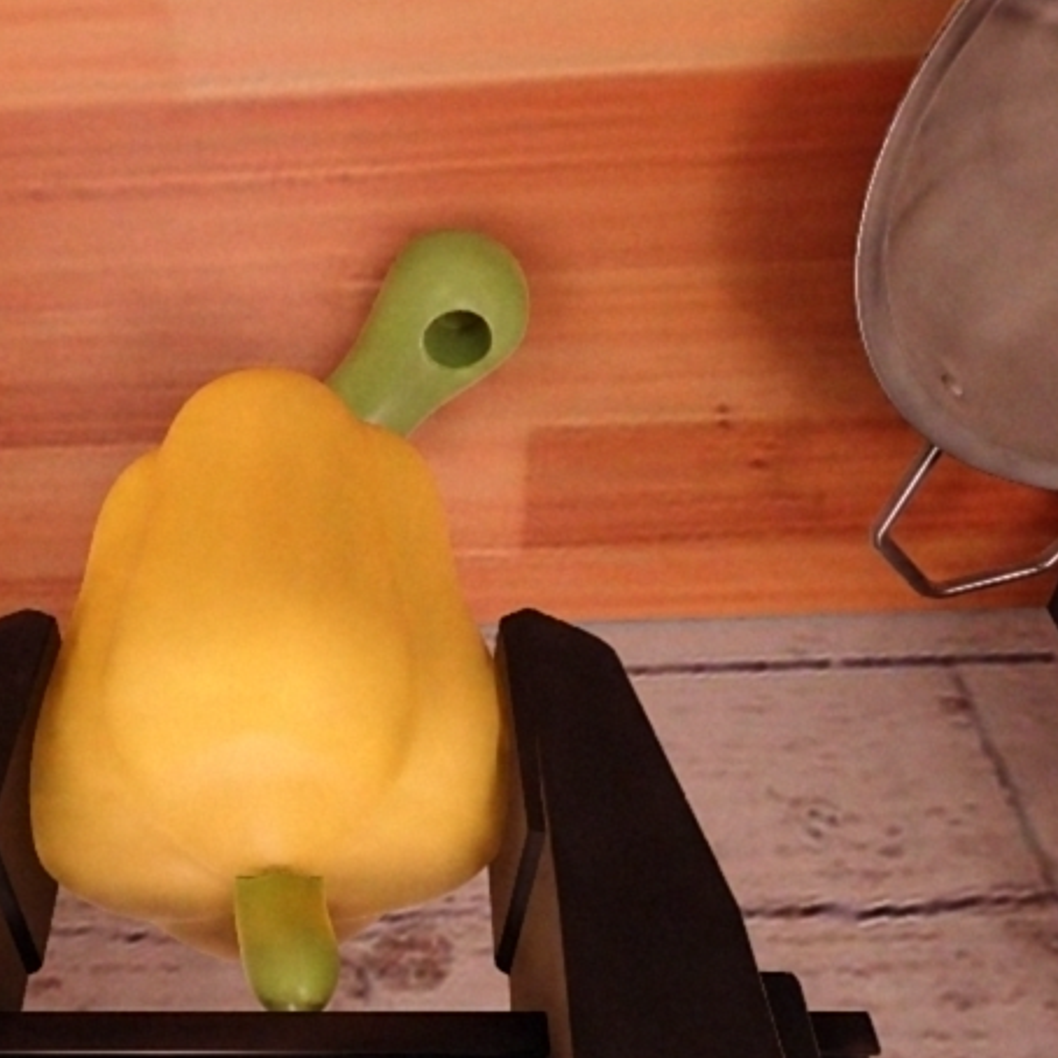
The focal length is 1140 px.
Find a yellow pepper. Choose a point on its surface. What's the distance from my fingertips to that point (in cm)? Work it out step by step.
Where the fingertips would meet: pixel (276, 677), depth ~ 12.4 cm
Yellow pepper: pixel (196, 660), depth ~ 9.7 cm
Ahead = object depth - fingertip depth = 9.7 - 12.4 = -2.7 cm
Right of the fingertips ~ -0.5 cm
Down from the fingertips ~ -0.4 cm
Distance = sqrt(ahead**2 + right**2 + down**2) = sqrt((-2.7)**2 + (-0.5)**2 + (-0.4)**2) = 2.8 cm
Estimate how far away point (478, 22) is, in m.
0.15
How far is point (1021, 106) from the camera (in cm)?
16.1
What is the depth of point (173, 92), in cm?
16.1
